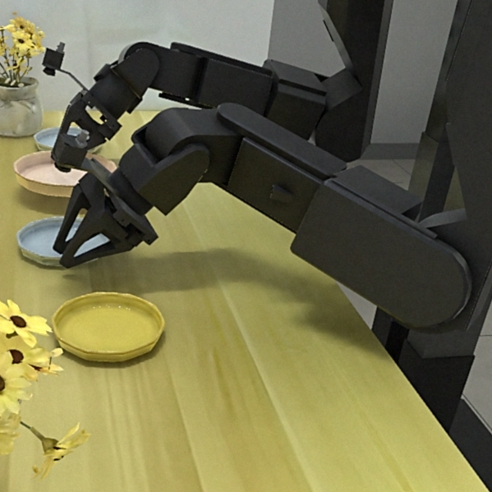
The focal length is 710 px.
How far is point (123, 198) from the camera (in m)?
0.74
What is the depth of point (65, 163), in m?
0.69
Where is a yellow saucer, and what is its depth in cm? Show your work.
Position in the image: (80, 333)
Edge pixels: (52, 326), (164, 326)
Size in the image = 164 - 52 = 112 px
Real size ~ 10.8 cm
Distance = focal length * real size / size in the image = 710 * 10.8 / 112 = 68.5 cm
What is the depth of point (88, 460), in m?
0.54
